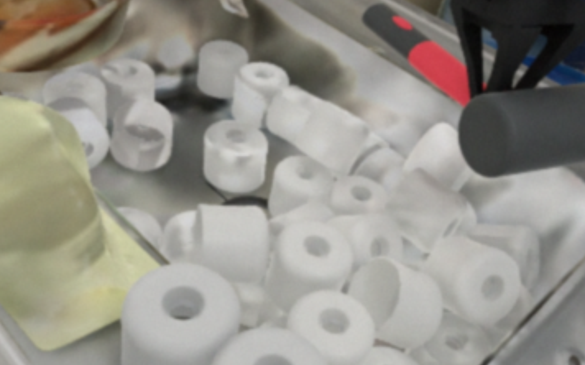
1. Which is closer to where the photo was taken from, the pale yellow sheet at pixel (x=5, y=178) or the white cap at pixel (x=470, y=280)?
The closer one is the pale yellow sheet.
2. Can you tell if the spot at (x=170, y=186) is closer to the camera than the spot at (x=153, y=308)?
No.
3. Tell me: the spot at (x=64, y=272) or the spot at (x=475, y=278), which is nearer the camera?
Should be the spot at (x=64, y=272).
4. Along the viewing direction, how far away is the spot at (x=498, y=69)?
Approximately 39.5 cm.
